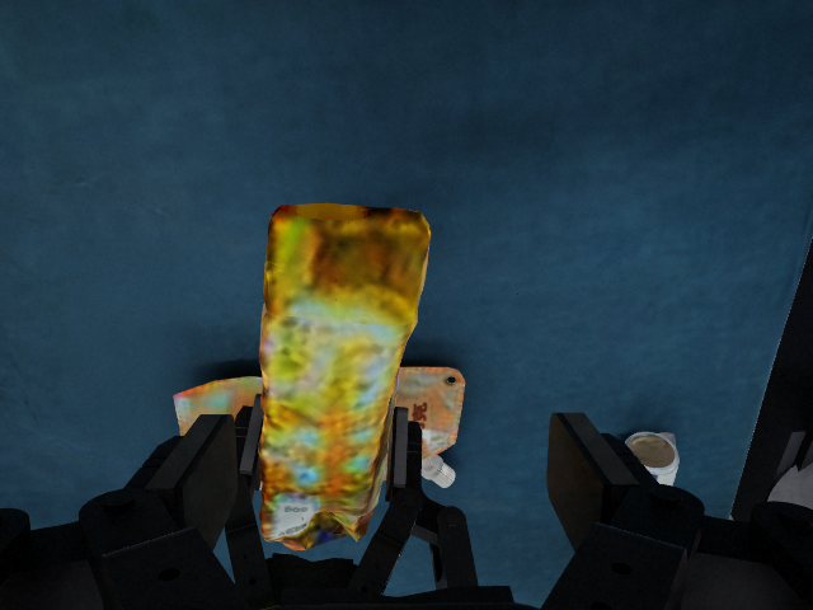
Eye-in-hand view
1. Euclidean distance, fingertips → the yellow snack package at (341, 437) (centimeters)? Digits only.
10.4
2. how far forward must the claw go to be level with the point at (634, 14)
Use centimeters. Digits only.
16.5
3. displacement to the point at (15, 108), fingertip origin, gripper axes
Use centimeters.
left: 18.0 / up: 9.1 / forward: 18.5
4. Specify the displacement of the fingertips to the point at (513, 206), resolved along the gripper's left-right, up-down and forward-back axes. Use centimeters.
right: 6.6 / up: 4.2 / forward: 20.4
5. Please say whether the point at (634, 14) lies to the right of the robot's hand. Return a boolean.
True
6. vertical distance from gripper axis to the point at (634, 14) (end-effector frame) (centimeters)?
up: 13.0
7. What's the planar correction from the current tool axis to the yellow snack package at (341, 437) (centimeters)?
left: 2.0 / down: 4.0
